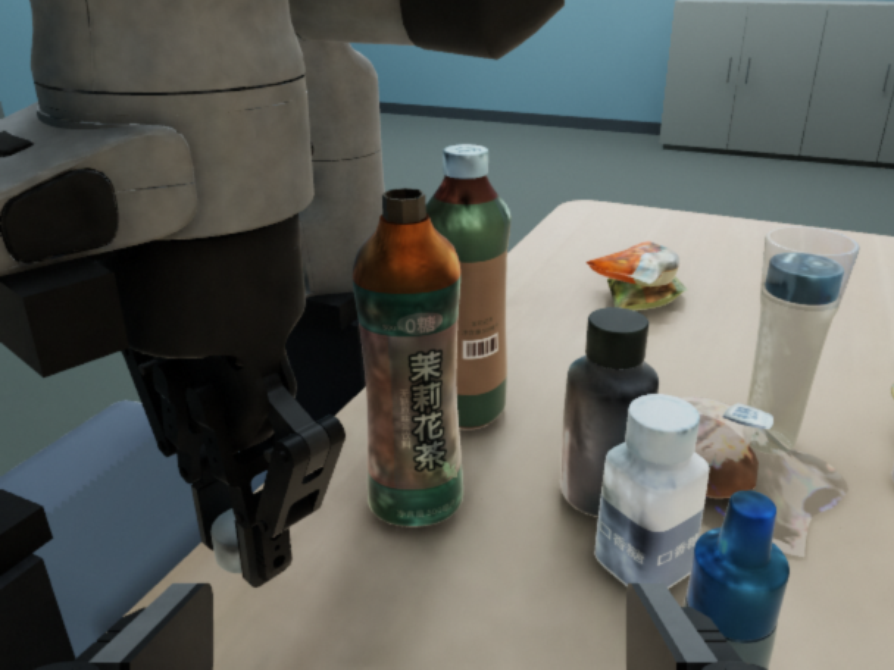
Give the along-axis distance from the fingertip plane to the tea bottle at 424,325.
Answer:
Approx. 26.2 cm.
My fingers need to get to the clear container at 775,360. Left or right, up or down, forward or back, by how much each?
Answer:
Right by 22.6 cm / up by 2.8 cm / forward by 36.6 cm.
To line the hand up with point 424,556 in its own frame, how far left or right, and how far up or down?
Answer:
Left by 1.8 cm / down by 9.0 cm.
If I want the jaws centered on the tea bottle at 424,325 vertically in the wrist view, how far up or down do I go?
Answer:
Up by 5.6 cm.
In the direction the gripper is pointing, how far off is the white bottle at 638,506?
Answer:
Approx. 25.3 cm.
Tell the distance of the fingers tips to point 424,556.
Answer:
Approx. 31.8 cm.
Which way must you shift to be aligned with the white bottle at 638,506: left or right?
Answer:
Right.
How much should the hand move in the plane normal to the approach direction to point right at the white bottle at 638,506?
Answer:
Right by 10.4 cm / down by 4.5 cm.
